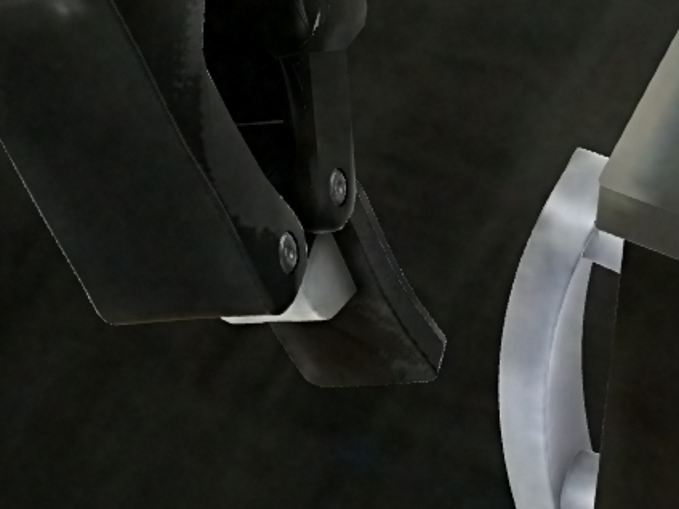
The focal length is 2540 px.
depth to point (x=111, y=290) - 32.9 centimetres
depth to point (x=212, y=140) - 31.0 centimetres
depth to point (x=172, y=183) - 31.1 centimetres
depth to point (x=7, y=109) - 31.1 centimetres
depth to point (x=120, y=114) - 30.5 centimetres
depth to point (x=114, y=247) - 32.3 centimetres
point (x=314, y=335) range from camera - 36.8 centimetres
